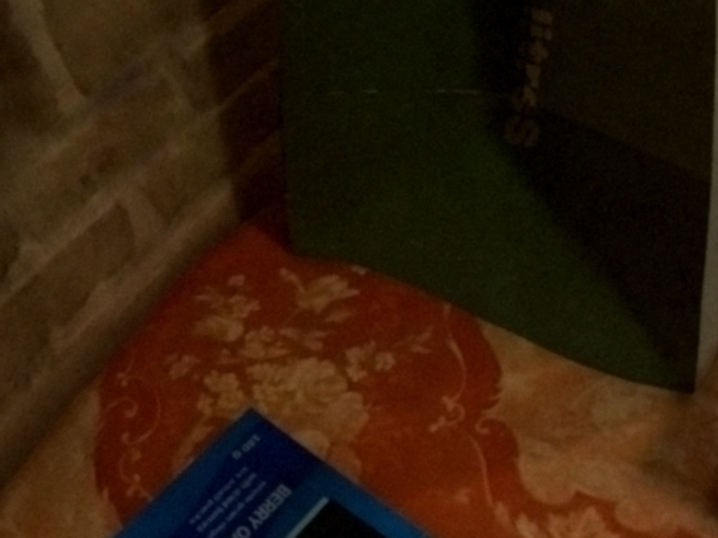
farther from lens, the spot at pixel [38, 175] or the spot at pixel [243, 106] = The spot at pixel [243, 106]
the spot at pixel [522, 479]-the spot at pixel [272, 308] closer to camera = The spot at pixel [522, 479]
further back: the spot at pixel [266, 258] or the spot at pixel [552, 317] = The spot at pixel [266, 258]
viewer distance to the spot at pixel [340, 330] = 47.7 centimetres
